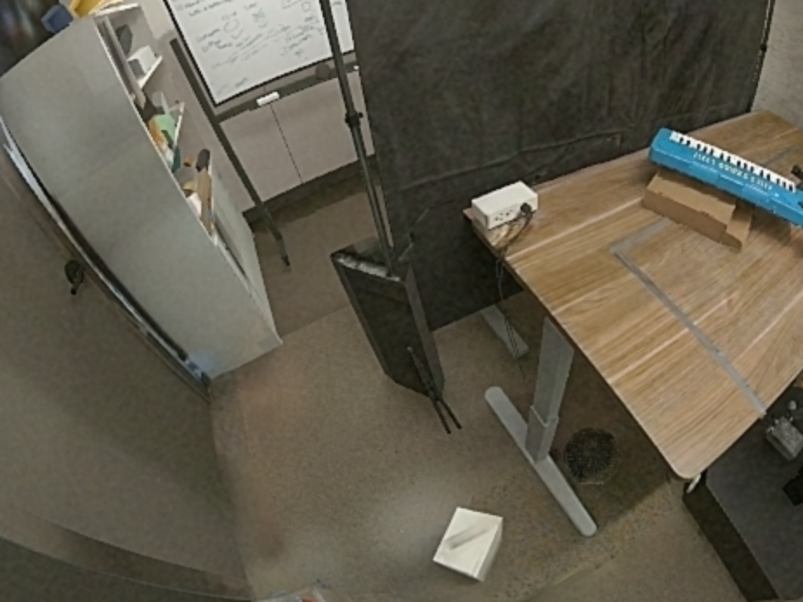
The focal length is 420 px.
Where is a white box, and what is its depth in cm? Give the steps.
Pixel: (500, 210)
Edges: (476, 216), (535, 193)
Apparent size = √((535 − 476)² + (216 − 193)²) = 63 px
Actual size ≈ 14.9 cm
Distance = focal length × actual size ÷ apparent size = 420 × 14.9 ÷ 63 = 99.3 cm
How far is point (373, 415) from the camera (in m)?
1.648
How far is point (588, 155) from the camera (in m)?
1.105
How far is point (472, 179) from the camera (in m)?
1.021
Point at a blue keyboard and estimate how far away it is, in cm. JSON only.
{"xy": [696, 151], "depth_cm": 82.4}
